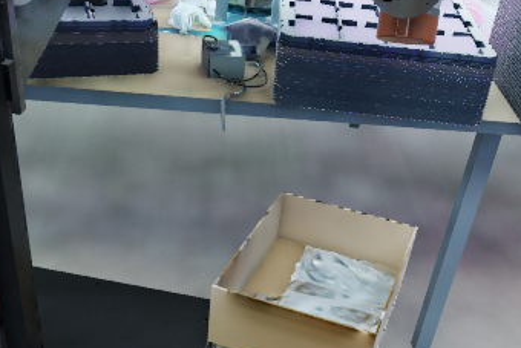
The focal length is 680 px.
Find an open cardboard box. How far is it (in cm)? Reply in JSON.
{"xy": [255, 318], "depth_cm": 119.9}
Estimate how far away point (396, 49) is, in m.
1.169
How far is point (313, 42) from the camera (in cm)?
116.7
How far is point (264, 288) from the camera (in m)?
1.383
